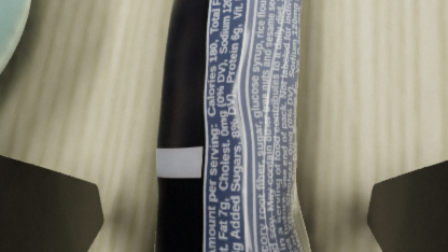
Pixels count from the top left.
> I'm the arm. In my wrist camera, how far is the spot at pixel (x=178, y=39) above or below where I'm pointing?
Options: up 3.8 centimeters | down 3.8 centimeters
up 3.8 centimeters
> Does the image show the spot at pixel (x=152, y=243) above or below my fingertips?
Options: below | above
below
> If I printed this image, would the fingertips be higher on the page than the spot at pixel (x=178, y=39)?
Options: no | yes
no
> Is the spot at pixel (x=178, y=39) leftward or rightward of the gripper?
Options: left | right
left
